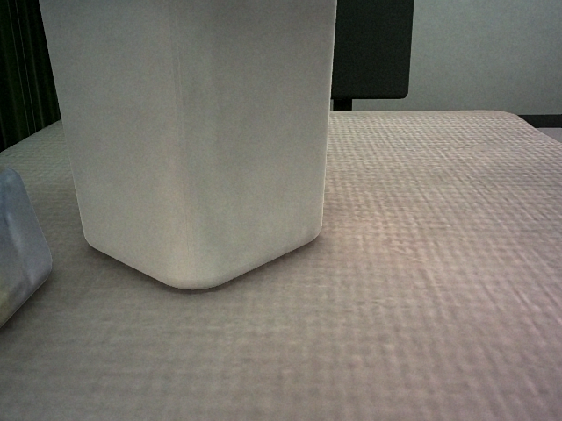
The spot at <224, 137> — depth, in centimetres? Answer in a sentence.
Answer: Measured from the camera, the spot at <224, 137> is 30 centimeters away.
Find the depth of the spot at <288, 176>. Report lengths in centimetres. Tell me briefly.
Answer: The spot at <288, 176> sits 35 centimeters from the camera.
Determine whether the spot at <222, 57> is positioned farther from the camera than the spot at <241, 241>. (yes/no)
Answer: No
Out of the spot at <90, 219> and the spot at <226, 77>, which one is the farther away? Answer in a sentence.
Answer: Comparing the spot at <226, 77> and the spot at <90, 219>, the more distant object is the spot at <90, 219>.
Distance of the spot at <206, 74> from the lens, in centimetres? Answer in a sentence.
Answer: In this image, the depth of the spot at <206, 74> is roughly 28 centimeters.
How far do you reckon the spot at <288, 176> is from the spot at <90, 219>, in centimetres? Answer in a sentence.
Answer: The Euclidean distance from the spot at <288, 176> to the spot at <90, 219> measures 13 centimeters.
